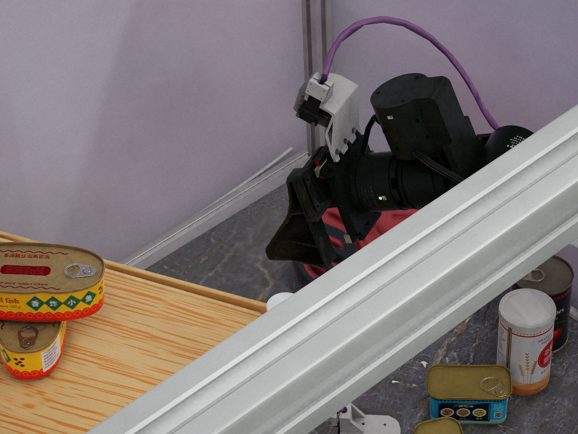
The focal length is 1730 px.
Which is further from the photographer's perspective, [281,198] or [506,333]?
[281,198]

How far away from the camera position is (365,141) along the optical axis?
65.03 inches

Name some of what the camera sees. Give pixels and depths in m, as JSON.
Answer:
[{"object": "oval canned food", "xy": [33, 286], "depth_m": 1.672}, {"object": "rectangular canned food", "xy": [487, 390], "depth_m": 2.004}]

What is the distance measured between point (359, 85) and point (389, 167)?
0.758 metres

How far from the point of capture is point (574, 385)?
2.072 m

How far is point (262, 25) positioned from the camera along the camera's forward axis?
227.9cm

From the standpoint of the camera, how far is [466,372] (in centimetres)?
203.0

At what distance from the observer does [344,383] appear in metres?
0.758

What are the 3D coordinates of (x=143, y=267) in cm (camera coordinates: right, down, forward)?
(-19.2, 6.6, 227.9)

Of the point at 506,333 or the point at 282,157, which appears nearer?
the point at 506,333

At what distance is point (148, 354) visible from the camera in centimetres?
171.9

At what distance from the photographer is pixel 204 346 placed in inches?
67.92

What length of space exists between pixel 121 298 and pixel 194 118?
535 mm

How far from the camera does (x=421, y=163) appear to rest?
1.600 m

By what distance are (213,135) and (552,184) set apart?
1.519 metres

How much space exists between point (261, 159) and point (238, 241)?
0.167m

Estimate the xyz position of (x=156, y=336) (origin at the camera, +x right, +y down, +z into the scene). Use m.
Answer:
(-0.133, 0.120, 1.739)

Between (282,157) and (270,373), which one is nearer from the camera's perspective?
(270,373)
